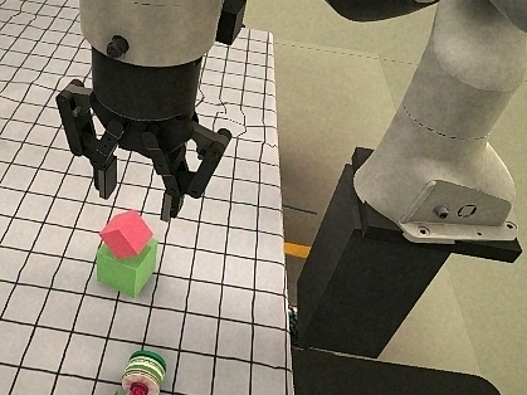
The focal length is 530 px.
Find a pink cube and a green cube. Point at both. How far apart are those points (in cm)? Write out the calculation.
Pink cube: at (131, 242), depth ~ 54.2 cm
Green cube: at (113, 274), depth ~ 58.2 cm
Offset across the image ~ 4.6 cm
Depth offset = 58.2 - 54.2 = 4.0 cm
Straight-line distance = sqrt(offset across the image**2 + depth offset**2) = sqrt(4.6**2 + 4.0**2) = 6.1 cm
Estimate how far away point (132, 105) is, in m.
0.346
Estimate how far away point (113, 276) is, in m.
0.584
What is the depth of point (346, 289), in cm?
81.0
